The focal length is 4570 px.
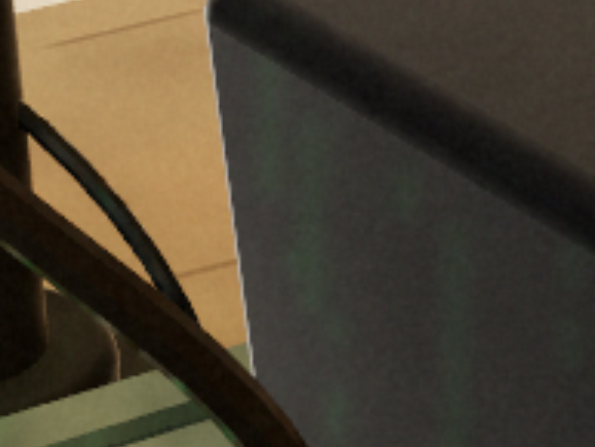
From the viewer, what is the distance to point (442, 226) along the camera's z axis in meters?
0.689

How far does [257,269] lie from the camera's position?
755 millimetres

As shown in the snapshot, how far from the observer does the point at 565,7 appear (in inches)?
28.21

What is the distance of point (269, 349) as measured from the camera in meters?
0.761

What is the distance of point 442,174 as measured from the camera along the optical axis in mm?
685

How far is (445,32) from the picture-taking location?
713 mm
